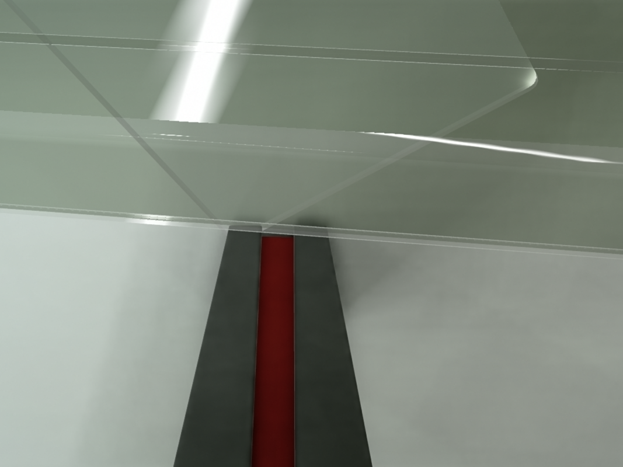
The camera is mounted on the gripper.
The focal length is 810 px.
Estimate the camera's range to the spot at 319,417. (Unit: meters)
The camera is 0.089 m from the spot at 319,417.
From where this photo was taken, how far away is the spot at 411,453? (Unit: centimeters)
It's about 15.2 cm away.
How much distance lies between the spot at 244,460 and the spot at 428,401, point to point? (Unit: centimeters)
It's about 6.6 cm.
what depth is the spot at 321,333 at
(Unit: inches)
About 3.9 in.
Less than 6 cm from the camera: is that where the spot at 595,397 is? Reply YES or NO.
NO
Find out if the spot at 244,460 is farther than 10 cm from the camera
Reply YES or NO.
NO
